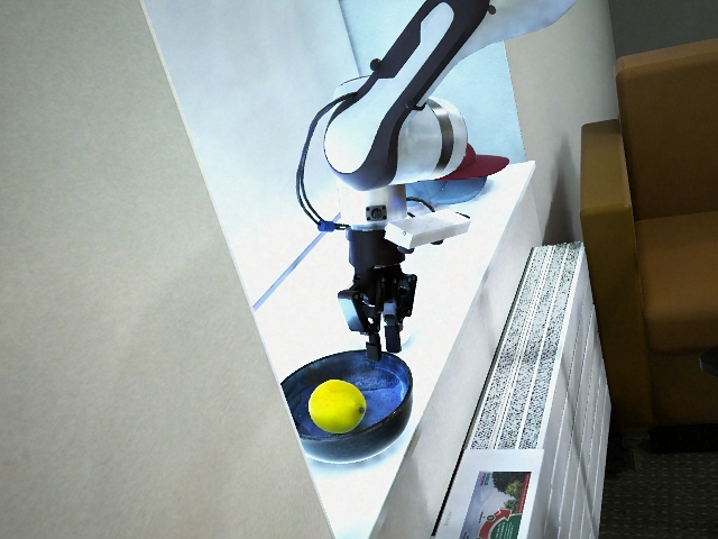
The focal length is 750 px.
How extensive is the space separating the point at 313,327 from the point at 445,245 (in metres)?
0.33

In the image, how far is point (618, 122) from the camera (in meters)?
2.17

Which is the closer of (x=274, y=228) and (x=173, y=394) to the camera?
(x=173, y=394)

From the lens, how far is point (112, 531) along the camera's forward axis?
0.48m

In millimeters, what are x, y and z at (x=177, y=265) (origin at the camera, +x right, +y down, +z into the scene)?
(-136, -3, 566)

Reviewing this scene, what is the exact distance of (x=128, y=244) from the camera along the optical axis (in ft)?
1.70

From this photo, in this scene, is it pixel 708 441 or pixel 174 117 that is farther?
pixel 708 441

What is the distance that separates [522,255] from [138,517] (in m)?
1.27

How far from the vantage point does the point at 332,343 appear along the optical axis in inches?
47.69

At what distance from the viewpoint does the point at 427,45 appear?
2.399 ft

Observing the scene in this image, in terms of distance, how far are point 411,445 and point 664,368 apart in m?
1.06

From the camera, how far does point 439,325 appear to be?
1171 mm

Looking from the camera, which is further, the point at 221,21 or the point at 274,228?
the point at 274,228

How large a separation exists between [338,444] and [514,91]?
44.79 inches

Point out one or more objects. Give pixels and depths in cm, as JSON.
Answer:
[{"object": "yellow fruit", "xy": [346, 409], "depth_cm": 91.8}]

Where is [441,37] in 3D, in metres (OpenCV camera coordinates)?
(0.079, -0.222, 0.723)

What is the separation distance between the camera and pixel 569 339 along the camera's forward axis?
1.40 m

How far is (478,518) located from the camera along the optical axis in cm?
100.6
